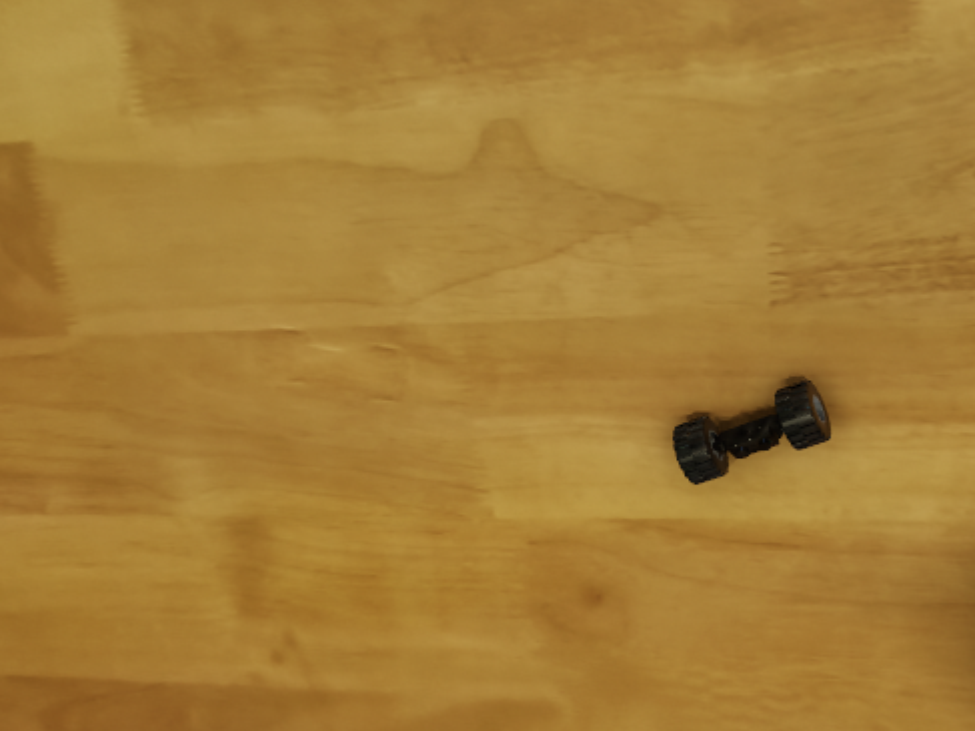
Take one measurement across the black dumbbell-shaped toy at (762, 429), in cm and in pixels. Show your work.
True span ≈ 5.1 cm
Edges: (676, 460), (824, 407)
Span in pixels = √((824 − 676)² + (460 − 407)²) = 157 px
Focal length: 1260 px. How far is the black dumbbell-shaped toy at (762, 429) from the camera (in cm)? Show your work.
Depth = focal length × true span / span in pixels = 1260 × 5.1 / 157 = 40.9 cm
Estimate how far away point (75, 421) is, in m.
0.492
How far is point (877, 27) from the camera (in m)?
0.377
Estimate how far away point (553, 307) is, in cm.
43.0
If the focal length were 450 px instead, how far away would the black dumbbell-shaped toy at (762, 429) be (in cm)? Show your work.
Depth = focal length × true span / span in pixels = 450 × 5.1 / 157 = 14.6 cm
